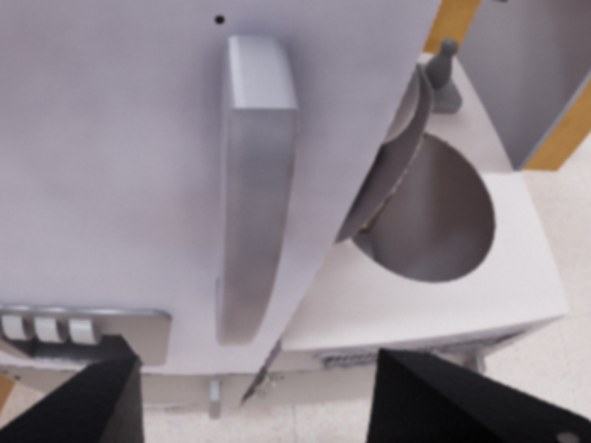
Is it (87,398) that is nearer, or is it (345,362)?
(87,398)

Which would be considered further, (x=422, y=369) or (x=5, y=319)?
(x=5, y=319)

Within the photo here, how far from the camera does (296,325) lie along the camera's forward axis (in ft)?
0.902

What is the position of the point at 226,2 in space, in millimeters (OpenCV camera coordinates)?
(-9, -34, 61)

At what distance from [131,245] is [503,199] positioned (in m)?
0.336

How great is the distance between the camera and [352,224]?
0.242 metres

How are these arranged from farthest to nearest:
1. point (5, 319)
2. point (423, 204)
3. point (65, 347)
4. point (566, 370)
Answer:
point (566, 370), point (423, 204), point (65, 347), point (5, 319)

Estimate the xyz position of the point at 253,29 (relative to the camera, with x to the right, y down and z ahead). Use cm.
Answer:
(-0.6, -3.1, 6.6)

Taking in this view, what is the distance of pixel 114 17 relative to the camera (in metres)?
0.059

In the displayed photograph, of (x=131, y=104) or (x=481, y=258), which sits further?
(x=481, y=258)

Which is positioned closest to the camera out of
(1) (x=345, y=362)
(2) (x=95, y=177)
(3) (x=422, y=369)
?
(3) (x=422, y=369)

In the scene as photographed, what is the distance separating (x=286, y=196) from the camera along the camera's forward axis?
0.223ft

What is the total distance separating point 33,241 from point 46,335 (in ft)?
0.268

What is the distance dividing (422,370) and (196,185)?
68 mm

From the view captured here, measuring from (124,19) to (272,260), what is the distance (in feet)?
0.159

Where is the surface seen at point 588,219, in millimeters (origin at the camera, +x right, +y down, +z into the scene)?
(805, 3, 1005)

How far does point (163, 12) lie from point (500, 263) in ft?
1.090

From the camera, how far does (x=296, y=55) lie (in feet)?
0.236

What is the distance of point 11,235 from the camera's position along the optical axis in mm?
111

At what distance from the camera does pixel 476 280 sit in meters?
0.315

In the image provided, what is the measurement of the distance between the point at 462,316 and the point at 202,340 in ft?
0.612

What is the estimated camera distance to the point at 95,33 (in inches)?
2.38

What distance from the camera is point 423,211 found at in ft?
1.870
